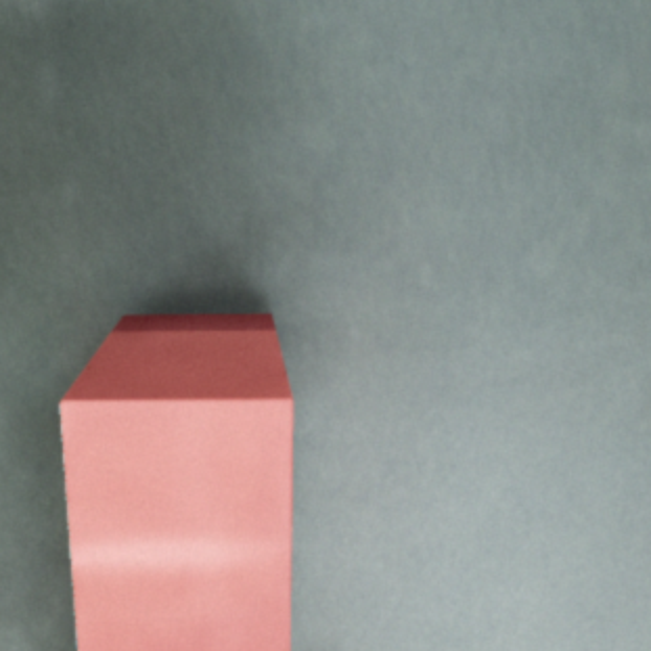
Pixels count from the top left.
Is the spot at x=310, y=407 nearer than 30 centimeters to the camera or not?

Yep

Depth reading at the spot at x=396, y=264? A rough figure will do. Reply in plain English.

It's roughly 22 centimeters from the lens.

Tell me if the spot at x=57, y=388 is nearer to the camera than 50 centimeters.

Yep

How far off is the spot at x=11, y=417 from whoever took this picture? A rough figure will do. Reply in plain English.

22 centimeters from the camera.

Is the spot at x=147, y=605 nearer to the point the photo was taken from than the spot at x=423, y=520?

Yep

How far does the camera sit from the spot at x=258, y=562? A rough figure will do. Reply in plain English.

It's 14 centimeters away.

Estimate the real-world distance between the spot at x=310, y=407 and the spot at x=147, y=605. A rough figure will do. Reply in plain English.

Estimated: 9 centimeters.

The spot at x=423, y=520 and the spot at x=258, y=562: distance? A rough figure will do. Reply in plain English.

Close to 10 centimeters.

